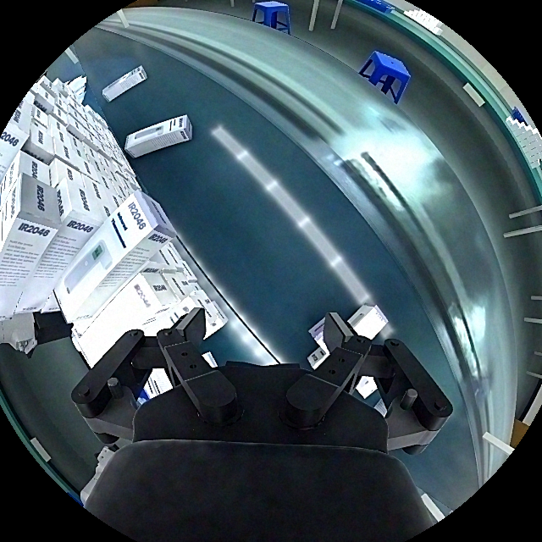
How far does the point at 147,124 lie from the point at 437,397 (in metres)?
0.716

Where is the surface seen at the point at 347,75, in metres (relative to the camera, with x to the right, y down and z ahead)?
(0.252, -0.642, 0.436)

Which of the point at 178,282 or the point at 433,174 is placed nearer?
the point at 178,282

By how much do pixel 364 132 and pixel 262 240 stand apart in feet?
1.316

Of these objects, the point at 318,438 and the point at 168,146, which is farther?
the point at 168,146

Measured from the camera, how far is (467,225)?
42.6cm

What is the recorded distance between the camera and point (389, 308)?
0.413 meters

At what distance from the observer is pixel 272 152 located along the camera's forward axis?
41.9 cm

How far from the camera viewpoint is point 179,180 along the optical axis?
0.409 meters

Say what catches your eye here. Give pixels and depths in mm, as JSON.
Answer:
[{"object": "white box", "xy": [127, 233], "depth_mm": 158}]

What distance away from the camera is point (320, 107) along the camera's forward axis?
42.3 cm

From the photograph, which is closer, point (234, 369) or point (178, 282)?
point (234, 369)

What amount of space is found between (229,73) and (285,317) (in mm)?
705

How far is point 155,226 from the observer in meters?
0.159

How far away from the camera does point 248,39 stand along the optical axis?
43.5 centimetres

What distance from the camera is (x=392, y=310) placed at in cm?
41.3

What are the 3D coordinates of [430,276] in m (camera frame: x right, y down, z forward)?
(0.398, 0.014, 0.413)

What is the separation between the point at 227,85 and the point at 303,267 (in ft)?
1.798
